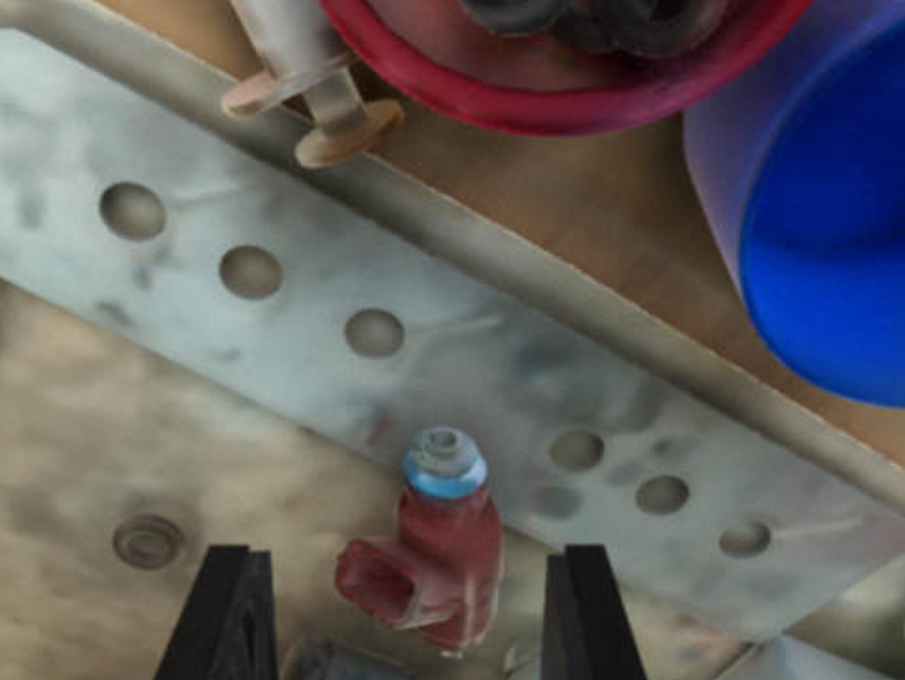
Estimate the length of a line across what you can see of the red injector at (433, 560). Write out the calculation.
Actual size ≈ 2.9 cm
Edge pixels: (391, 626), (486, 480)
Apparent size = sqrt((486 - 391)^2 + (626 - 480)^2) = 174 px
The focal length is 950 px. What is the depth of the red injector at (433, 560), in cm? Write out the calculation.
Depth = focal length * actual size / apparent size = 950 * 2.9 / 174 = 15.8 cm
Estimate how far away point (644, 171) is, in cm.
15.2
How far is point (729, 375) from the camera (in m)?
0.172
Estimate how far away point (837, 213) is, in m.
0.153
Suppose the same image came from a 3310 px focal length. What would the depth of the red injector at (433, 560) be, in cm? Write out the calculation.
Depth = focal length * actual size / apparent size = 3310 * 2.9 / 174 = 55.2 cm
